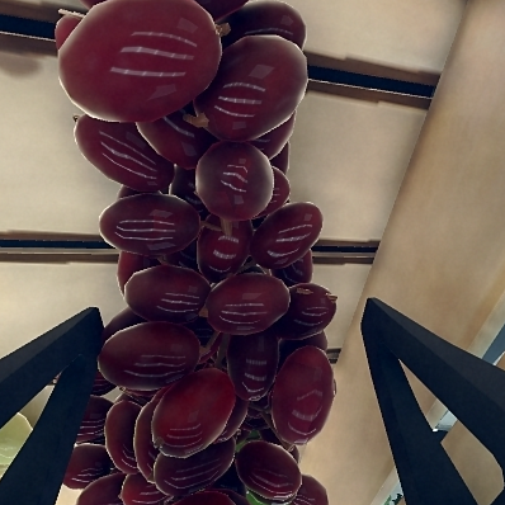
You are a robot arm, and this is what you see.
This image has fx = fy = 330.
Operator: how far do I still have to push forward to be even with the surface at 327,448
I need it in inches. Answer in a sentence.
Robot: The forward distance from the fingertips along the gripper's pointing direction to the surface at 327,448 is 1.0 inches.
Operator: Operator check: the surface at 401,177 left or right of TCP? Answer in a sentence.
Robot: Horizontally, the surface at 401,177 is offset from the gripper to the right.
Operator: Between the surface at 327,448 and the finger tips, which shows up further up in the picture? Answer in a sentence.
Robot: The finger tips are further up in the picture.
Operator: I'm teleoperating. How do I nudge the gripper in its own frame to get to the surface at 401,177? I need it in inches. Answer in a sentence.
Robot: The hand-frame displacement from the fingertips to the surface at 401,177 is 2.8 inches to the right, 1.2 inches up and 1.9 inches forward.
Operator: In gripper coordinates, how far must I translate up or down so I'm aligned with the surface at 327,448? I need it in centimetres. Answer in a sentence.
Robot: The up/down move of the end effector in its own frame that lines it up with the surface at 327,448 is 13.9 centimetres down.
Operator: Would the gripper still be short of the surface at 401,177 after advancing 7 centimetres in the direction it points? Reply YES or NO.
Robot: NO
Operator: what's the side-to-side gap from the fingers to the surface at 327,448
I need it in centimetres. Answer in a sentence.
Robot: The TCP must translate sideways to align with the surface at 327,448, by 5.1 centimetres to the right.
